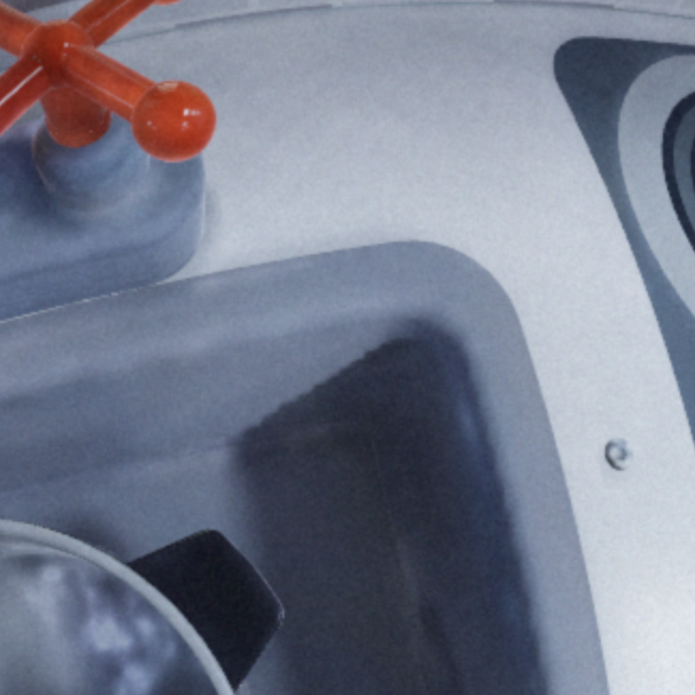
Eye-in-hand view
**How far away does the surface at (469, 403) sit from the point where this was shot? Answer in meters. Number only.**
0.149

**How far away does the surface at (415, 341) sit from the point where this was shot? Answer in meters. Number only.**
0.161

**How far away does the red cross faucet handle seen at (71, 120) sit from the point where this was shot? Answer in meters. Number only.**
0.109

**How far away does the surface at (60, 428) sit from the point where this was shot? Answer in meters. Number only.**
0.161

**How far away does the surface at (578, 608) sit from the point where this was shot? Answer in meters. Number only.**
0.134

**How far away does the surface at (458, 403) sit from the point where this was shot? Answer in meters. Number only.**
0.153

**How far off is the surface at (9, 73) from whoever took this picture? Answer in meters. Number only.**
0.094

